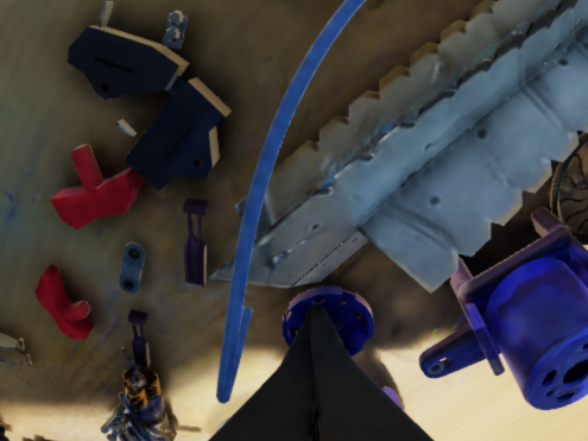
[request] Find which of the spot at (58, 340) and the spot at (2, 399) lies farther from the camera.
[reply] spot at (2, 399)
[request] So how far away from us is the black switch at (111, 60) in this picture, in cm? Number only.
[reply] 7.9
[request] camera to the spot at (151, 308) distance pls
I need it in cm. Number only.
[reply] 12.1
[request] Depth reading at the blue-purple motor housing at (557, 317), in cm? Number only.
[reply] 7.2
